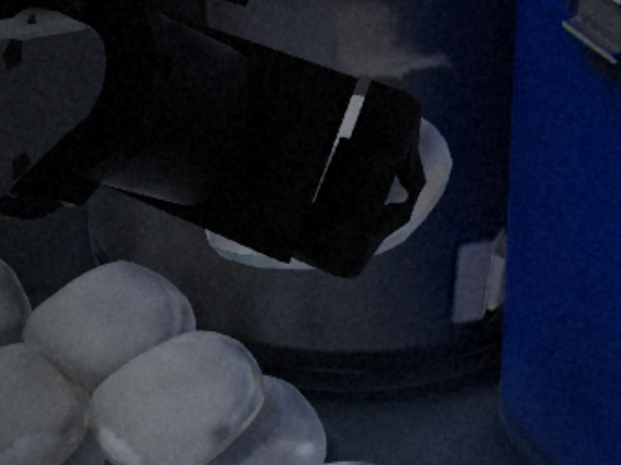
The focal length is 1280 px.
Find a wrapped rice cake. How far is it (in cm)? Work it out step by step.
Pixel: (211, 374)
Opposite edges: (104, 454), (252, 355)
Apparent size = sqrt((252 - 104)^2 + (454 - 355)^2) = 178 px
Actual size ≈ 9.9 cm
Distance = focal length * actual size / apparent size = 1280 * 9.9 / 178 = 71.2 cm
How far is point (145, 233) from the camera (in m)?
0.786
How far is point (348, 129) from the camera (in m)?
0.514
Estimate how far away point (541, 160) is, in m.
0.637
